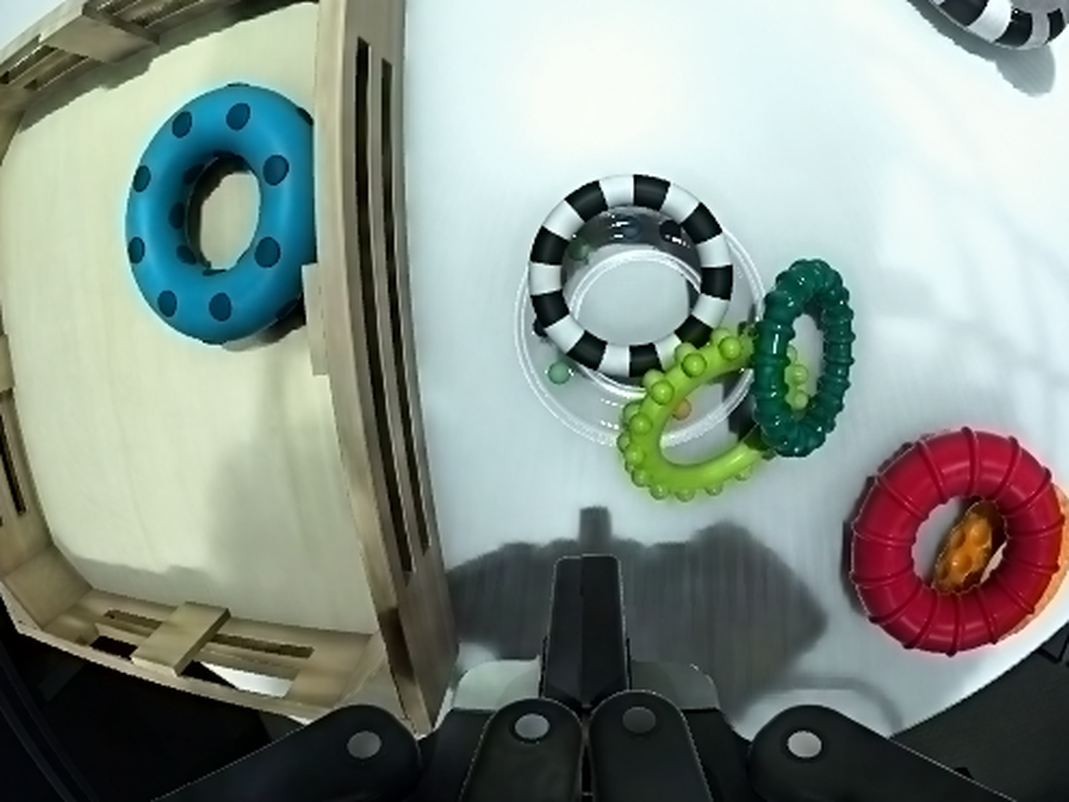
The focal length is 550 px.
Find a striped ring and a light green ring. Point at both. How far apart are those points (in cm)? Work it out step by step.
Striped ring: at (542, 264), depth ~ 15.3 cm
Light green ring: at (658, 384), depth ~ 15.3 cm
Offset in the image plane ~ 4.7 cm
Depth offset = 15.3 - 15.3 = 0.0 cm
Total distance = sqrt(offset in the image plane**2 + depth offset**2) = sqrt(4.7**2 + 0.0**2) = 4.7 cm
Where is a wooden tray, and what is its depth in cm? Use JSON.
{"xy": [298, 568], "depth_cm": 21.5}
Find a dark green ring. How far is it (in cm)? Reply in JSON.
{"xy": [792, 300], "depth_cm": 14.5}
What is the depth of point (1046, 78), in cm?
15.7
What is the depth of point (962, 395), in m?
0.196
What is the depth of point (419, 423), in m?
0.195
